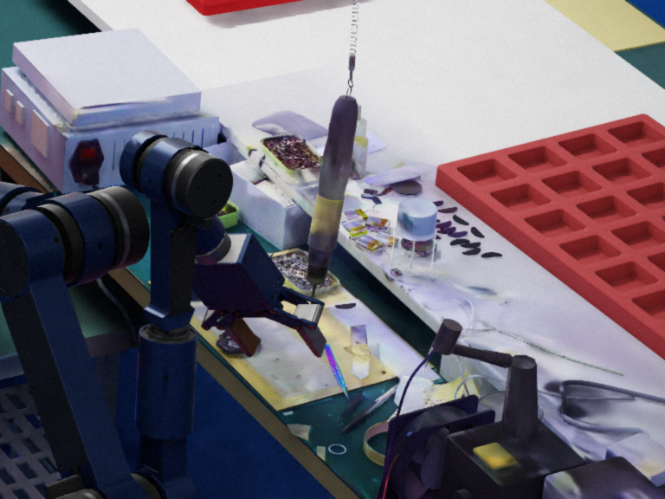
1. Compare the depth of the spot at column 56, row 473 and the spot at column 331, row 412. Which is farther?
I'd go with the spot at column 56, row 473.
2. Give the depth of the transparent bottle @ column 410, row 260 relative to the camera. Give it in meters.
The depth is 4.29 m.
3. Tell me which of the spot at column 44, row 73 and the spot at column 260, row 298 is more distant from the lens.
The spot at column 44, row 73 is the more distant one.
